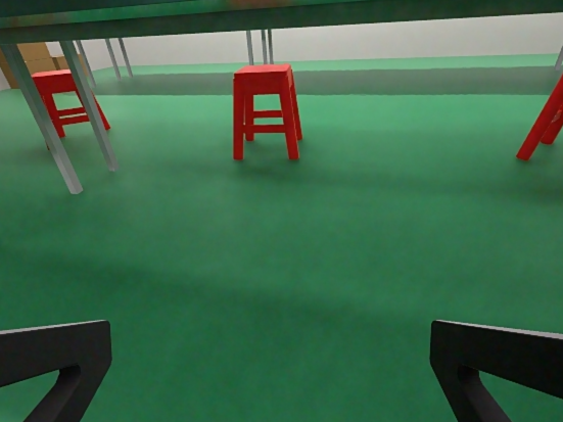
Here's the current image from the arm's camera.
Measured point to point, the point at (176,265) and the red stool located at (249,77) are 104.0 centimeters apart.
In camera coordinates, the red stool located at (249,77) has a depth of 157.5 centimeters.
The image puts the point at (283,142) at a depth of 200.4 centimeters.
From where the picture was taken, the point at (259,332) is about 80.8 centimeters away.
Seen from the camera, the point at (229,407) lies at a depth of 65.7 centimeters.
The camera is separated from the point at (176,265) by 105.0 centimeters.
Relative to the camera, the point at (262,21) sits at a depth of 59.1 centimeters.
